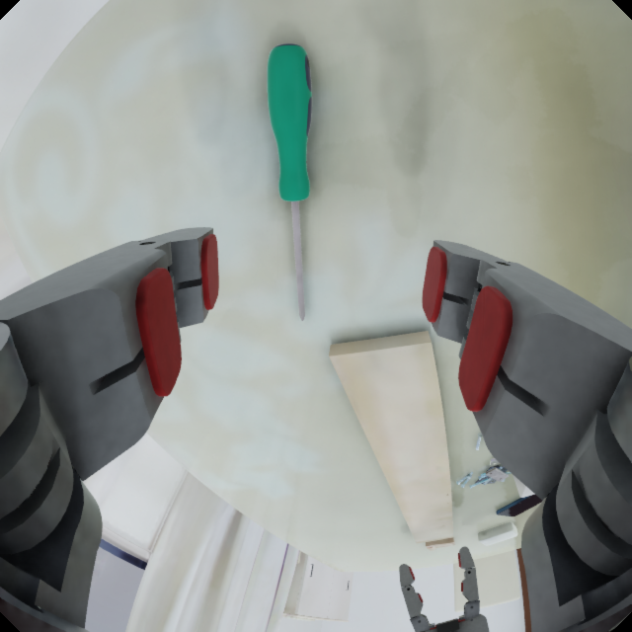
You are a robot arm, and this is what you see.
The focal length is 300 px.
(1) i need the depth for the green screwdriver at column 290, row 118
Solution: 14.1 cm
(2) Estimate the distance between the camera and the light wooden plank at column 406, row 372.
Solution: 23.8 cm
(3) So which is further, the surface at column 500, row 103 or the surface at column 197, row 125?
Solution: The surface at column 197, row 125
